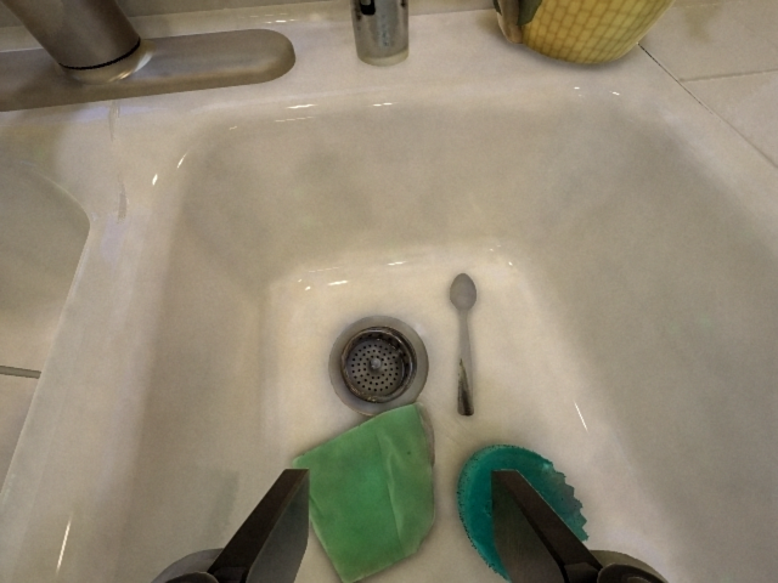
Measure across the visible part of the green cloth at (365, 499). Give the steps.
Physical span ≈ 12.2 cm
Edges: (312, 526), (433, 465)
Span in the image = sqrt((433 - 312)^2 + (526 - 465)^2) = 136 px
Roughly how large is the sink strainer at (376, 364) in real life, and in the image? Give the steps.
Physical span ≈ 8.4 cm
Edges: (376, 329), (376, 402)
Span in the image = 402 - 329 = 73 px
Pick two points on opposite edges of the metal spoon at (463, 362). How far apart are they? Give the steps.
Physical span ≈ 16.9 cm
Edges: (463, 273), (463, 415)
Span in the image = 415 - 273 = 142 px
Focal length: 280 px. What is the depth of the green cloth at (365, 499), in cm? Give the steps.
Depth = focal length * physical span / span in the image = 280 * 12.2 / 136 = 25.1 cm
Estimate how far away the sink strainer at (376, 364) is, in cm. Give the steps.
Depth = focal length * physical span / span in the image = 280 * 8.4 / 73 = 32.2 cm
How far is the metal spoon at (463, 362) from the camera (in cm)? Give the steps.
Depth = focal length * physical span / span in the image = 280 * 16.9 / 142 = 33.3 cm
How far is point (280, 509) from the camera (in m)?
0.064
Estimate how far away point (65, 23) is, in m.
0.167
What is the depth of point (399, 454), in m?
0.273
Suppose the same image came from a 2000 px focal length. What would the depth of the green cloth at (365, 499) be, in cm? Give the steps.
Depth = focal length * physical span / span in the image = 2000 * 12.2 / 136 = 179.4 cm
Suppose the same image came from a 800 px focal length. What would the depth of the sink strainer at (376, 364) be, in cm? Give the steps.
Depth = focal length * physical span / span in the image = 800 * 8.4 / 73 = 92.1 cm
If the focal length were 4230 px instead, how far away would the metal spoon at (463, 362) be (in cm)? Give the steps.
Depth = focal length * physical span / span in the image = 4230 * 16.9 / 142 = 503.4 cm
